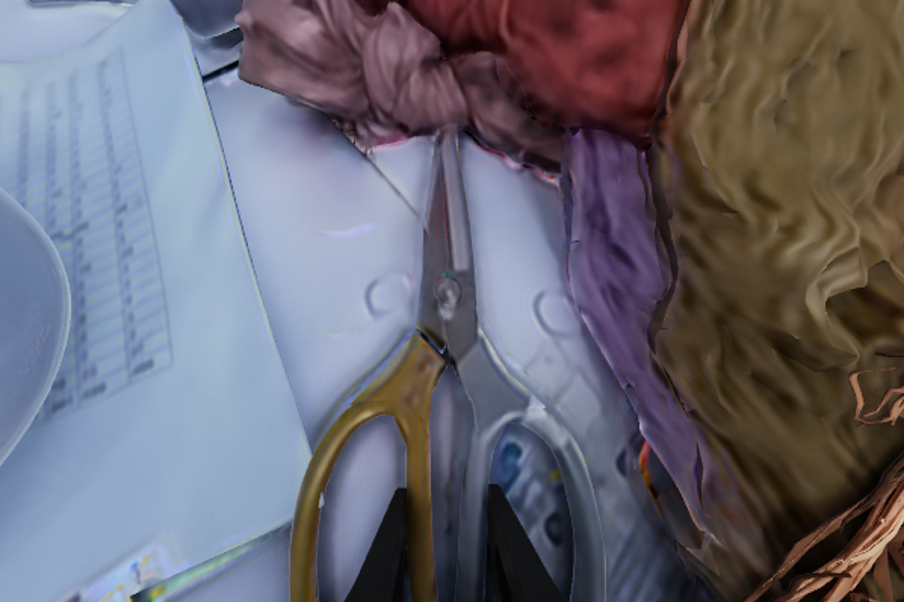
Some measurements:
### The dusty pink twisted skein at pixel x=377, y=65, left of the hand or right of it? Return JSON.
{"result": "left"}

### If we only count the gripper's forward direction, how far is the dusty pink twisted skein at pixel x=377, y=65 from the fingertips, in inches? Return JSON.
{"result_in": 3.7}

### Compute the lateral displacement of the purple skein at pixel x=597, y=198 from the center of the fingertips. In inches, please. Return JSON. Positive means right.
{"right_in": 2.4}

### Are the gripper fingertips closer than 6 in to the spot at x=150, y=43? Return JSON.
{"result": false}

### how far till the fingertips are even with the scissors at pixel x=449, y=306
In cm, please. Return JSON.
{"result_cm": 4.2}

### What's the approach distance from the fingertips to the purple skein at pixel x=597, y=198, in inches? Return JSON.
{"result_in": 2.5}

